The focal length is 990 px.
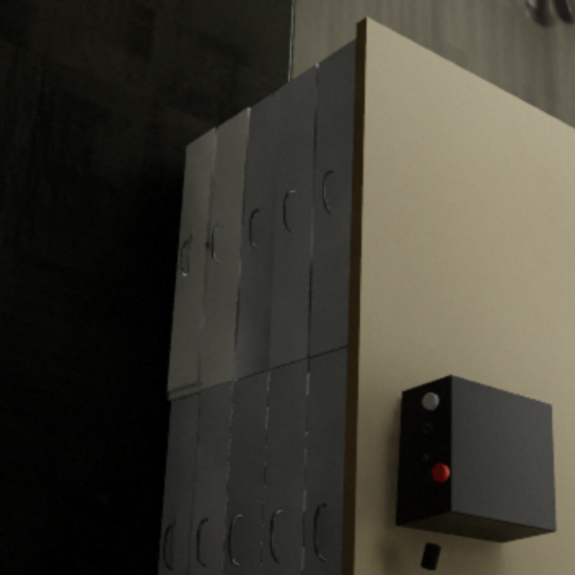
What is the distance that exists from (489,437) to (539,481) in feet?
0.544

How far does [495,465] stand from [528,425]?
14.7 cm

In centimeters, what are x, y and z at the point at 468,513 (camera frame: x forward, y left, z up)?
(191.1, -34.5, -43.4)

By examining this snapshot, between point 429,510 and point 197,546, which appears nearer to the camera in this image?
point 429,510

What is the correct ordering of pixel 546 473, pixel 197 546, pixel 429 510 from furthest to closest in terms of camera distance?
pixel 197 546
pixel 546 473
pixel 429 510

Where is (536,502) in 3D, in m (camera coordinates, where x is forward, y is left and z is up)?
(2.048, -0.508, -0.440)

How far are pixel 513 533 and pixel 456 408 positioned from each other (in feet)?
1.035

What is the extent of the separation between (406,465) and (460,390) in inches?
7.27

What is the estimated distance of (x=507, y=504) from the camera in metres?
1.990

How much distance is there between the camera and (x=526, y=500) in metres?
2.030

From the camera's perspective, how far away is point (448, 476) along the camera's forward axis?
1910 millimetres

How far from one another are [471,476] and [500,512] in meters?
0.101

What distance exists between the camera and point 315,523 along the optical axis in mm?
2021

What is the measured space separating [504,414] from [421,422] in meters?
0.183

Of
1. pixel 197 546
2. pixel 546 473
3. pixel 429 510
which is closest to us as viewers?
pixel 429 510

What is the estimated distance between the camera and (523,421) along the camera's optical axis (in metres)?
2.092

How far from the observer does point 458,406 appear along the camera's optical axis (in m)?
1.975

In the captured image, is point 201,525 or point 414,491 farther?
point 201,525

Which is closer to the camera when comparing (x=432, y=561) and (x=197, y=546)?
(x=432, y=561)

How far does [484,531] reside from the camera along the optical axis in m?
2.045

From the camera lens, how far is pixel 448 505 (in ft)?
6.196

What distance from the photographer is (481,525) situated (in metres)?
1.991

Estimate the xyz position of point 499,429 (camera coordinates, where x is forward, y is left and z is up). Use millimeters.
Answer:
(2035, -430, -289)
